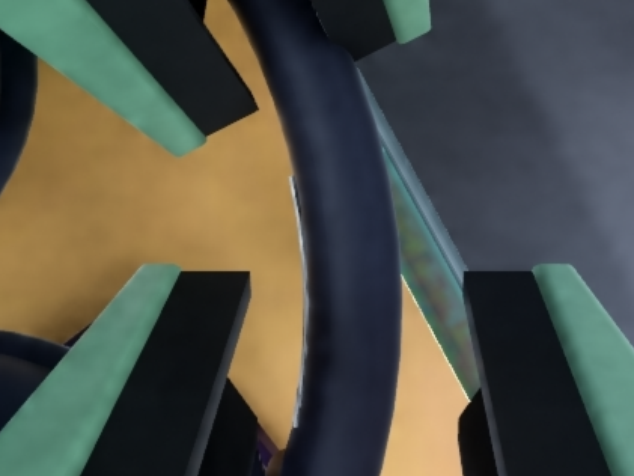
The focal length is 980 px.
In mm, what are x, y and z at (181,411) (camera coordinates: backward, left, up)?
(-80, 11, -14)

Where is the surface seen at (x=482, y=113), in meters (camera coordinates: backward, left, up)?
(-0.919, -0.156, 0.117)

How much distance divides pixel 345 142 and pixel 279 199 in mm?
97

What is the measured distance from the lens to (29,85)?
0.13m

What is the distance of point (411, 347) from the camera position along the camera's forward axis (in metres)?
0.21

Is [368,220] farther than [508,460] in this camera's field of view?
Yes

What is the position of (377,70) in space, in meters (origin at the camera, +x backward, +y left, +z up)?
(-0.920, -0.056, 0.157)

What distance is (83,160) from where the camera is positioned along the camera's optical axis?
21.4 centimetres

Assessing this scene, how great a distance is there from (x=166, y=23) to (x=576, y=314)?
0.164 feet

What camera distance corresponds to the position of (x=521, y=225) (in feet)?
3.05

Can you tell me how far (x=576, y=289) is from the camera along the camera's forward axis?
9.8cm

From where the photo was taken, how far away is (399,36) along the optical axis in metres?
0.12

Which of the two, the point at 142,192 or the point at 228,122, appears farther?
the point at 142,192

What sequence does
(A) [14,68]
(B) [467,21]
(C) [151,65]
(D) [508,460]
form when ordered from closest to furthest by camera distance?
(D) [508,460]
(C) [151,65]
(A) [14,68]
(B) [467,21]

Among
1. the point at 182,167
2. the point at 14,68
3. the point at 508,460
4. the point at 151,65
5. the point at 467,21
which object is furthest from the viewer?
the point at 467,21

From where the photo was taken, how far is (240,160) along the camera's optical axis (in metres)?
0.21

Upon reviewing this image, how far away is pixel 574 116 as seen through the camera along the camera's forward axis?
2.994ft

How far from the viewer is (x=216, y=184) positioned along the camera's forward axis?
212mm

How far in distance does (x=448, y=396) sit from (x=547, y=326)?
0.13 m

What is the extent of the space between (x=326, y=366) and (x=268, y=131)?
10.0cm

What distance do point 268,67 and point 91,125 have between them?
0.10m

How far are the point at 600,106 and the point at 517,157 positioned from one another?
0.297 feet

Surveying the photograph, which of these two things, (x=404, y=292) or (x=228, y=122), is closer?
(x=228, y=122)
